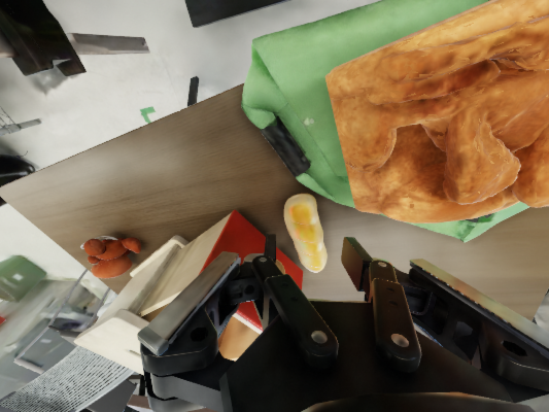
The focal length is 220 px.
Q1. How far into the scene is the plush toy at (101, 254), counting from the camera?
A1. About 28.0 cm.

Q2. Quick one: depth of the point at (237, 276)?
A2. About 11.4 cm.

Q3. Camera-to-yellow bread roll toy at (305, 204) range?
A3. About 19.7 cm.

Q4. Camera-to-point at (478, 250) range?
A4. About 21.6 cm.

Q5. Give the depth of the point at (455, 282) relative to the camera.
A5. About 10.1 cm.

